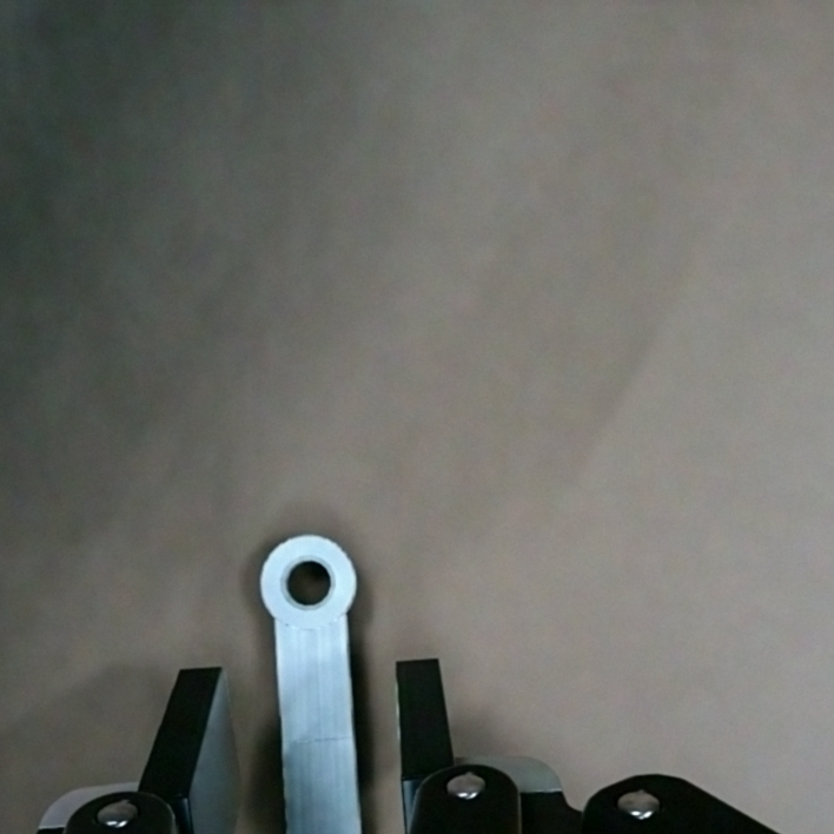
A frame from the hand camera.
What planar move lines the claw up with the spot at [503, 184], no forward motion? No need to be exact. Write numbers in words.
Three centimetres to the right / eight centimetres up
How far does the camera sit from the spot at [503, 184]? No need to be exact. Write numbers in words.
Nineteen centimetres
